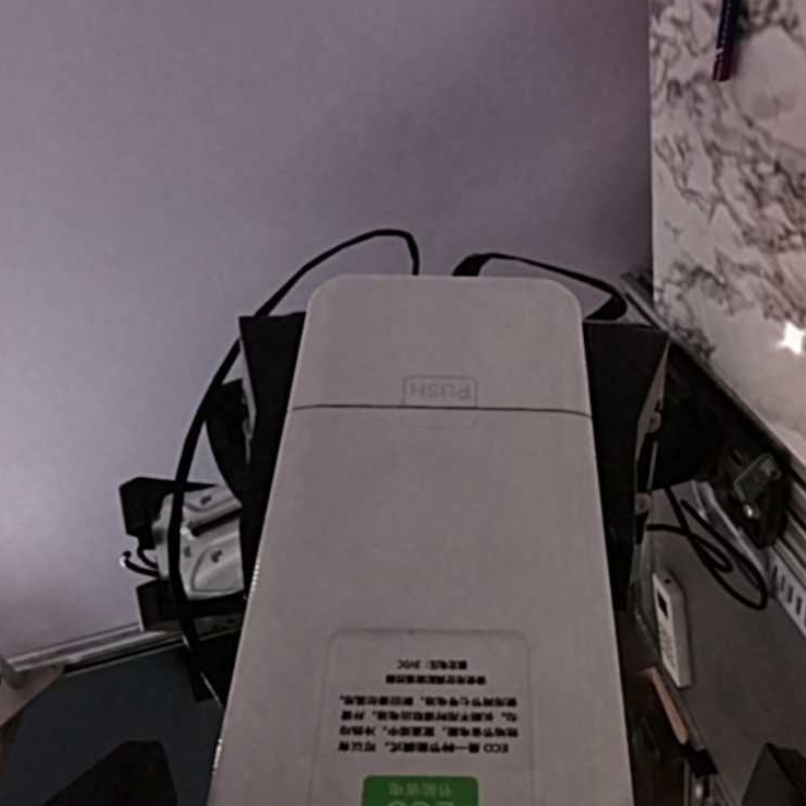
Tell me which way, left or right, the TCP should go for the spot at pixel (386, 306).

Left

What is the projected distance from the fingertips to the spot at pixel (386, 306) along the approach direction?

Roughly 2.9 in

